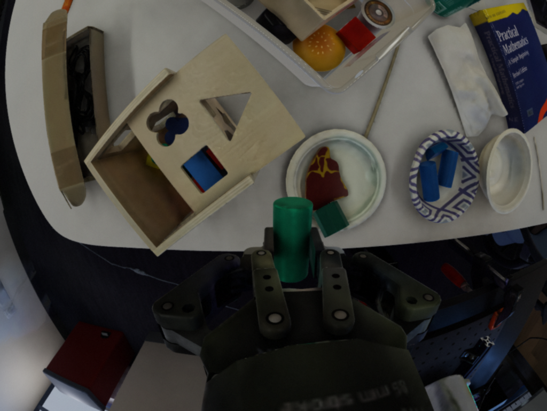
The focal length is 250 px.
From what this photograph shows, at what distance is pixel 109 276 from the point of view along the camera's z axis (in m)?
1.330

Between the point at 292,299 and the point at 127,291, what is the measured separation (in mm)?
1670

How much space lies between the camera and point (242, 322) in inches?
3.57

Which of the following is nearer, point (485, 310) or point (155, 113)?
point (155, 113)

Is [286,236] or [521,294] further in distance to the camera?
[521,294]

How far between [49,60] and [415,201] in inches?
22.26

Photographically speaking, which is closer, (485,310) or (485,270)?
(485,310)

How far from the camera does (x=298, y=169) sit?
34.7 centimetres

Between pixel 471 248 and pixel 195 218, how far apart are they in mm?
442

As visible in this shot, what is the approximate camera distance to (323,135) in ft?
1.065

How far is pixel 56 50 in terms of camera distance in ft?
0.633

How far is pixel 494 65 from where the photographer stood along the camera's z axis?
0.271m

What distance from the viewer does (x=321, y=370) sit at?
1.76 inches

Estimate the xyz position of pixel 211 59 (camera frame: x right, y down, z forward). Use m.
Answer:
(-0.056, -0.134, 0.194)

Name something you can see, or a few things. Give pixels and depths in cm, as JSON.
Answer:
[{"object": "white crumpled sheet", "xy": [459, 68], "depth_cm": 28.2}, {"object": "white bowl", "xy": [501, 160], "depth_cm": 33.4}, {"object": "cardboard box", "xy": [65, 162], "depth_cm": 24.3}, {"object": "wooden shape sorter cube", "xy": [162, 202], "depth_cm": 30.1}, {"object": "red bin", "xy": [95, 374], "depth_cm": 107.9}]

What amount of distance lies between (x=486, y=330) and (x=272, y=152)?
455 millimetres

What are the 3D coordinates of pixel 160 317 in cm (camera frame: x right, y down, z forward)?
(-4.7, 4.7, 8.9)

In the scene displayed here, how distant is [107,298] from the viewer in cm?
139.6
